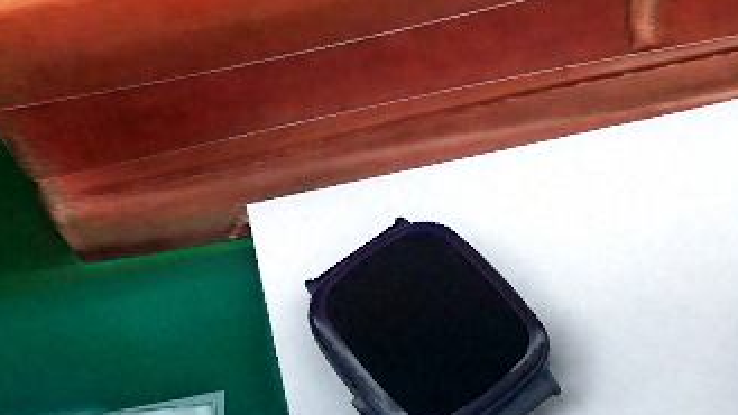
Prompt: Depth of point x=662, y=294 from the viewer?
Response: Point x=662, y=294 sits about 29.0 cm away.

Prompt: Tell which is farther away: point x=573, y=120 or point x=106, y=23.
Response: I'd go with point x=573, y=120.

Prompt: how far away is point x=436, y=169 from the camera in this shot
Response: Roughly 31.7 cm from the viewpoint.

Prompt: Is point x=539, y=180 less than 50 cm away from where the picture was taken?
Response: Yes.

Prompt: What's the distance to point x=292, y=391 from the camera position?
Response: Roughly 28.9 cm from the viewpoint.

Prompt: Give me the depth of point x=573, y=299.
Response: Somewhere near 29.2 cm.

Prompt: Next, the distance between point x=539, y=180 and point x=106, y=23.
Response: I'd say 11.5 cm.

